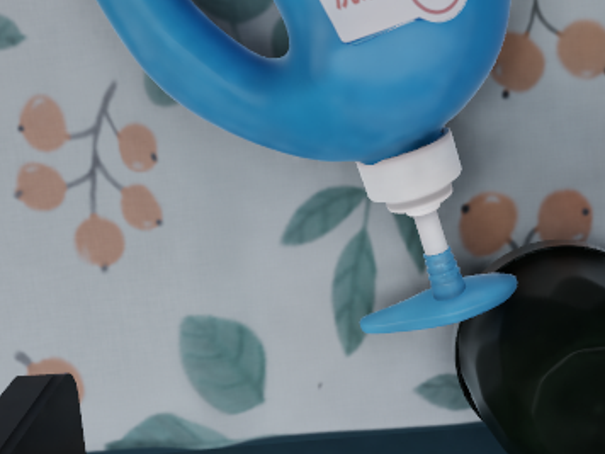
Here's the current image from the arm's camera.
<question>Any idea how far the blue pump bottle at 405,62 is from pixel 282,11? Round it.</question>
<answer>0.04 meters</answer>
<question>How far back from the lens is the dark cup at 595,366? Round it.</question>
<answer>0.35 meters</answer>
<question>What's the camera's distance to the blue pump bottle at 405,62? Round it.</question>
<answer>0.33 meters</answer>
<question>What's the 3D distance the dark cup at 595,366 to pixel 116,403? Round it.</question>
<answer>0.19 meters</answer>
